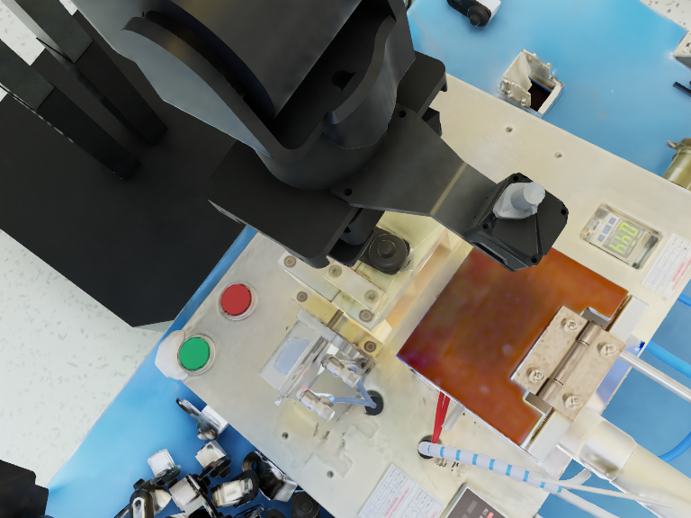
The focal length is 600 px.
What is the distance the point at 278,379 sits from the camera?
0.36 m

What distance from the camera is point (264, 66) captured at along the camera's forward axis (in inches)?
6.30

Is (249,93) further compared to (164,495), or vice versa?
(164,495)

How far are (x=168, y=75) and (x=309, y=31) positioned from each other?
0.04m

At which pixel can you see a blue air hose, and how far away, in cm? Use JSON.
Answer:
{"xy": [685, 370], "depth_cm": 42.8}

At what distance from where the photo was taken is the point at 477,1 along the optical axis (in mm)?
603

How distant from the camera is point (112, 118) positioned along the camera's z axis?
127.9cm

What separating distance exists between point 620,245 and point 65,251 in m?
1.12

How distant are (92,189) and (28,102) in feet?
1.25

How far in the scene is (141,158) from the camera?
4.139ft

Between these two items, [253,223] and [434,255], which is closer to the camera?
[253,223]

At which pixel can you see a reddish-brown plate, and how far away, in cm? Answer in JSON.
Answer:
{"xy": [492, 307], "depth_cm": 34.6}

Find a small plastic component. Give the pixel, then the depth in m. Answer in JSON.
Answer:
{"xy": [165, 464], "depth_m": 0.532}

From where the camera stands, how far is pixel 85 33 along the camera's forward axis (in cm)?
90.4

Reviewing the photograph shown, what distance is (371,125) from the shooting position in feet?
0.69

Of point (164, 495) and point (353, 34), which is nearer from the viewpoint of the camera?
point (353, 34)

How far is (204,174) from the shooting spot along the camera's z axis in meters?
1.25

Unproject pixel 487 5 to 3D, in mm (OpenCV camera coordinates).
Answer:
(144, -257, 607)

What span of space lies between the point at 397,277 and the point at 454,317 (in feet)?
0.16

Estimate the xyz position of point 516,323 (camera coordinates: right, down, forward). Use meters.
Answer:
(0.097, 0.037, 0.340)
